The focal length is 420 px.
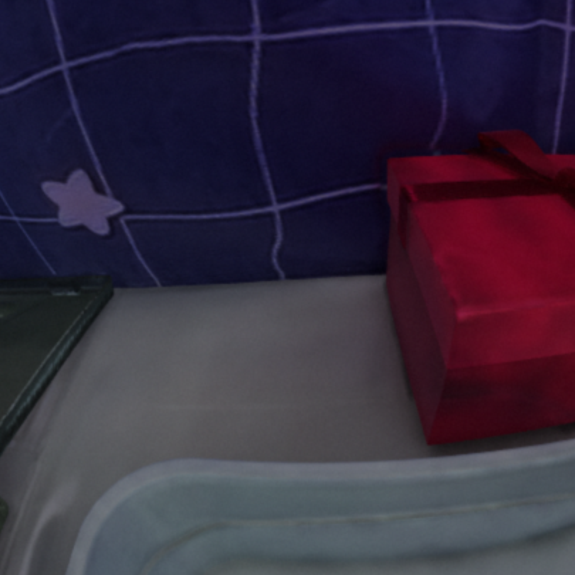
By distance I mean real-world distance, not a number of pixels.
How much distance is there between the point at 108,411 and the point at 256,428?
9.1cm

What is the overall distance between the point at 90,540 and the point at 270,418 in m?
0.124

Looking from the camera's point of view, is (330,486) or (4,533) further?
(4,533)

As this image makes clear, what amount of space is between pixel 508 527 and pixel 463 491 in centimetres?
4.0

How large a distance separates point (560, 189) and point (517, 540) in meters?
0.175

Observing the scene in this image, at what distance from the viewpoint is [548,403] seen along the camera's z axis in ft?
0.547

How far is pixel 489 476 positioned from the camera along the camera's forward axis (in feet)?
0.362

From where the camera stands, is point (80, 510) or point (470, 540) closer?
point (470, 540)

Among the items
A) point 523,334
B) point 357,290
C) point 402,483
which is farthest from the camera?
point 357,290

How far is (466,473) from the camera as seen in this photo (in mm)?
110

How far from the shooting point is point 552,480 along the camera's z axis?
112mm

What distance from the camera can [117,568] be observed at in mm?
109

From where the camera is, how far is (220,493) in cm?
12.6

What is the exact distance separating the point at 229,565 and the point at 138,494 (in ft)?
0.213

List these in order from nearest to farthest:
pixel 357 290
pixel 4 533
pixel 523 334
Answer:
pixel 523 334, pixel 4 533, pixel 357 290

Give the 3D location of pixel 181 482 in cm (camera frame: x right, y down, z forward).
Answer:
(-3.5, 6.3, 12.2)

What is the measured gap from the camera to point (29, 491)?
0.601 ft

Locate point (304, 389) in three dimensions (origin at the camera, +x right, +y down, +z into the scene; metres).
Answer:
(0.009, 0.057, 0.227)

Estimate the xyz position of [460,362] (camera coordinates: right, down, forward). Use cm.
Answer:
(6.4, 2.9, 14.4)

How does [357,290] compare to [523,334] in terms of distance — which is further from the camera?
[357,290]

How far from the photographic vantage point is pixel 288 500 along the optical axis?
0.124m

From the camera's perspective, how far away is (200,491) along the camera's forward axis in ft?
0.415

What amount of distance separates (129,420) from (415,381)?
6.28 inches
